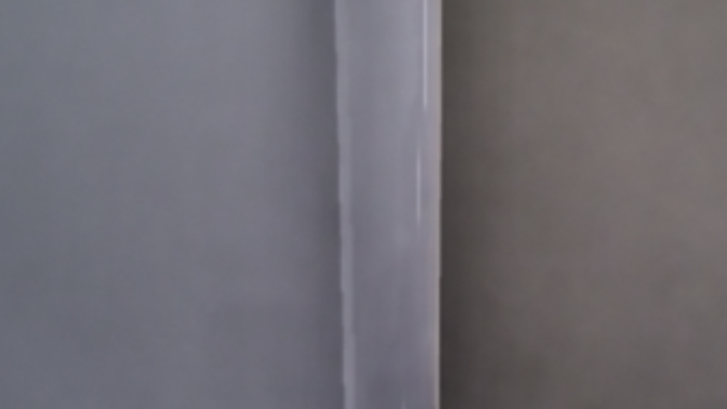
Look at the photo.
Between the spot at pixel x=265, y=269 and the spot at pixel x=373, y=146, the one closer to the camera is the spot at pixel x=373, y=146.
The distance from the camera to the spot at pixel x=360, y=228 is 4.5 in.
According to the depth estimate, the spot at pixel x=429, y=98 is 4.2 in from the camera.
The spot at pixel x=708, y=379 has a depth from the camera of 4.6 in.
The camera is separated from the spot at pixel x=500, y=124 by 4.9 in.
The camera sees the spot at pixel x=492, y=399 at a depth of 5.3 in.
